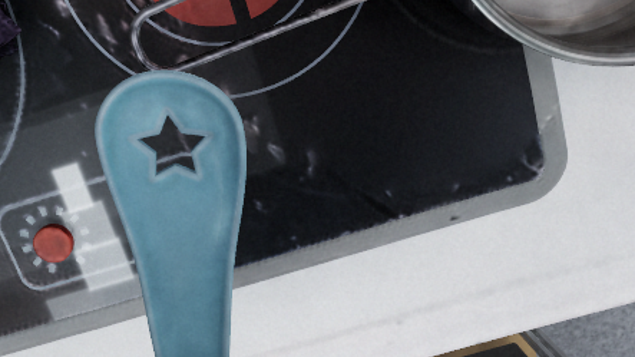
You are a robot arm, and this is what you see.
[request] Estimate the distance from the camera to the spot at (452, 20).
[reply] 0.168 metres
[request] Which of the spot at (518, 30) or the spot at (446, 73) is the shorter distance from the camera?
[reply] The spot at (518, 30)
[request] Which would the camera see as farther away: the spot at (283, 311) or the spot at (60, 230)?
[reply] The spot at (283, 311)
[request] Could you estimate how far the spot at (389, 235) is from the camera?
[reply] 0.183 metres
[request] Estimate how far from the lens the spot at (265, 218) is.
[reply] 0.176 metres
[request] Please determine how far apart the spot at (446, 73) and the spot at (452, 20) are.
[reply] 0.015 metres
